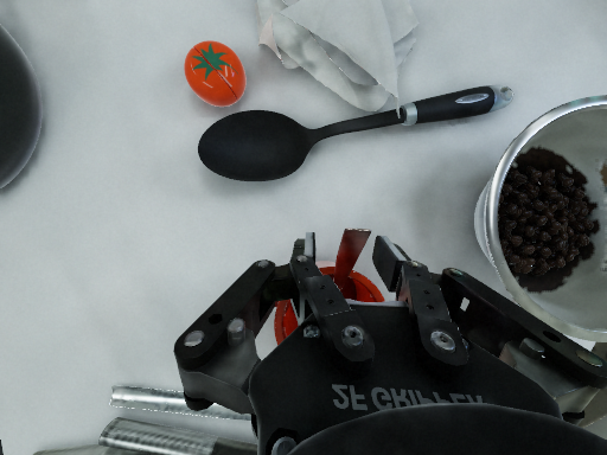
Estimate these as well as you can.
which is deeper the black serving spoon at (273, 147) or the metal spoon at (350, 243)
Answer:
the black serving spoon
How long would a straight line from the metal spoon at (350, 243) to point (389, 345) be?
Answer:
~0.074 m
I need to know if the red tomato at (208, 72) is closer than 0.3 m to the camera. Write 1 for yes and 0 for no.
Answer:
1
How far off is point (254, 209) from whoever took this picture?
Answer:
~0.265 m
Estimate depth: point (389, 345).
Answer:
~0.075 m
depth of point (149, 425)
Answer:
~0.258 m
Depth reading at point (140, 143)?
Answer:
~0.265 m
